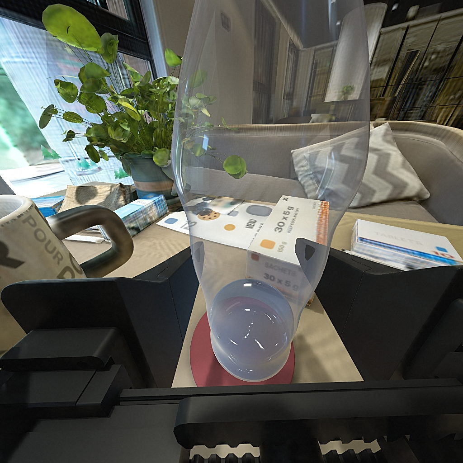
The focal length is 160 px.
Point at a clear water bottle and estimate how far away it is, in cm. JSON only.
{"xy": [257, 60], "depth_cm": 2.9}
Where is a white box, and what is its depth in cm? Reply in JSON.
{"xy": [425, 248], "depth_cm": 20.3}
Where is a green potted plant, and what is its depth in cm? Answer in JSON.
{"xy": [155, 167], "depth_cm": 34.6}
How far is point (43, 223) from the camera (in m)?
0.104
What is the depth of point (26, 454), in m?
0.030
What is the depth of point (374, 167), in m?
0.762
